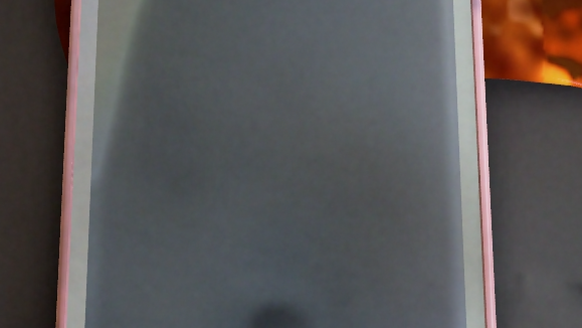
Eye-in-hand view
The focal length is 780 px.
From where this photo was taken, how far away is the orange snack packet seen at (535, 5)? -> 14.3 cm from the camera.
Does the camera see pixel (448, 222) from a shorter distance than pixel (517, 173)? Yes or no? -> yes
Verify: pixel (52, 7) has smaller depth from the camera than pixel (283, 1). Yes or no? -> no
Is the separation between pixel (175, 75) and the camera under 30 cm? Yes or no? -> yes
